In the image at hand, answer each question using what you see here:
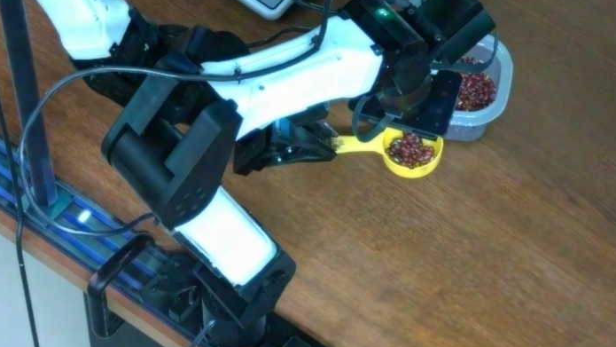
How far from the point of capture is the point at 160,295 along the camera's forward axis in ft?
7.969

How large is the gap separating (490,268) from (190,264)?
1.028 feet

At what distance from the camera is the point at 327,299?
246.7cm

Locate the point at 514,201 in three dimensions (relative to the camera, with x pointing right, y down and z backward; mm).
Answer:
(220, 30, -2534)

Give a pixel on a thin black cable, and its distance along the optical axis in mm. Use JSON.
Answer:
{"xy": [7, 142], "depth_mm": 2401}

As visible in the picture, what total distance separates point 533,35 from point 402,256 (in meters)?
0.327

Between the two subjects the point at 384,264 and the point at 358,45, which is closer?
the point at 358,45

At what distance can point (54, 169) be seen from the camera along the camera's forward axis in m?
2.552

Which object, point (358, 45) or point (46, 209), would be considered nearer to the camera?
point (358, 45)

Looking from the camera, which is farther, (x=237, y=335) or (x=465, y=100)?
(x=465, y=100)

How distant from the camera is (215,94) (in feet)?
6.727

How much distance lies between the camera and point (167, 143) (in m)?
2.072

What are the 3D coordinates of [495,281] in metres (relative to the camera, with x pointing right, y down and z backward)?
(0.194, 0.113, -2.480)

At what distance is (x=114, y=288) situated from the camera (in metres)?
2.469

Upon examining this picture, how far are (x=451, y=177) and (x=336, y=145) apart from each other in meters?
0.143

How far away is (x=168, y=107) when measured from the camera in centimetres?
207.1

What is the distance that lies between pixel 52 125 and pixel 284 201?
26.8cm

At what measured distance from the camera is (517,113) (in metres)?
2.597
